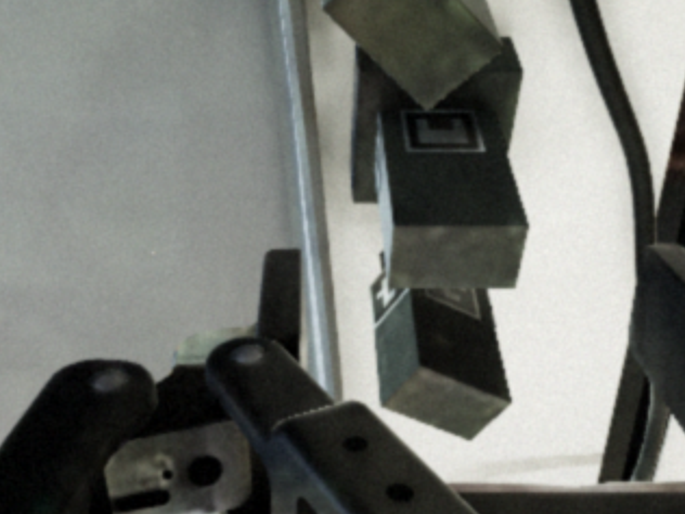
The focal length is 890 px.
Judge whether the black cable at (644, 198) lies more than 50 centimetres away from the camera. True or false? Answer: False.
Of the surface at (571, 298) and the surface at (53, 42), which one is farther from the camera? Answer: The surface at (571, 298).
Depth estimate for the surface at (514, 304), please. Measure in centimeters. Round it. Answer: 31 centimetres.
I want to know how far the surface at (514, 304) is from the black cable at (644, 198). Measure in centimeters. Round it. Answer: 6 centimetres.
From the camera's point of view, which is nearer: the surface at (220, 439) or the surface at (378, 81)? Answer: The surface at (220, 439).
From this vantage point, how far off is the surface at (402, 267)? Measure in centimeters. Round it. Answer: 21 centimetres.
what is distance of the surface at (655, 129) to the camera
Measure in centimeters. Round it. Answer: 26 centimetres.
